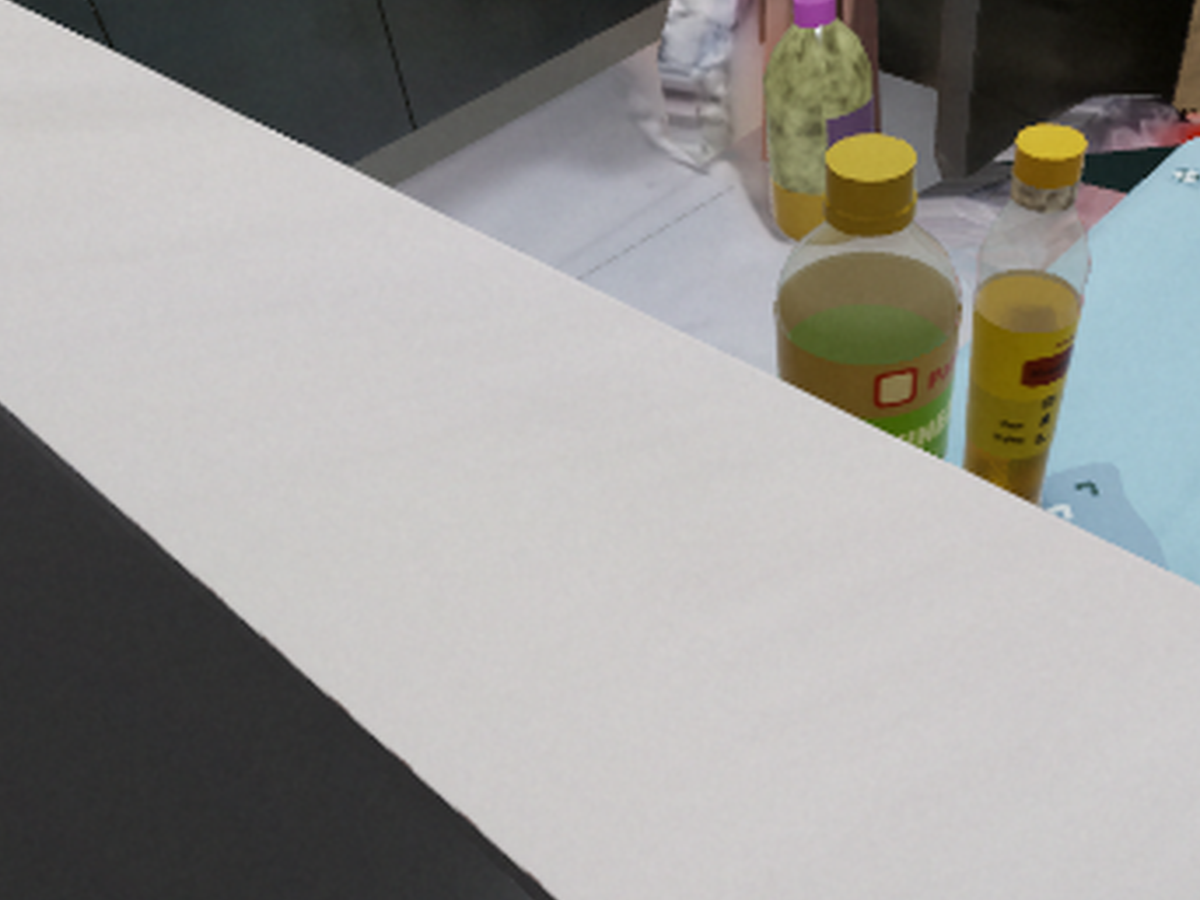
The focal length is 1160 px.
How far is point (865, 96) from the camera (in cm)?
145.6
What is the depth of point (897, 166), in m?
0.36
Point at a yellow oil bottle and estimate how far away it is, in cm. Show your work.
Position in the image: (1040, 246)
Endpoints: (972, 300), (1080, 322)
Span in pixels = √((1080 − 972)² + (322 − 300)²) = 110 px
True span ≈ 4.7 cm
Depth = focal length × true span ÷ span in pixels = 1160 × 4.7 ÷ 110 = 49.6 cm
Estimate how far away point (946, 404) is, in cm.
42.2
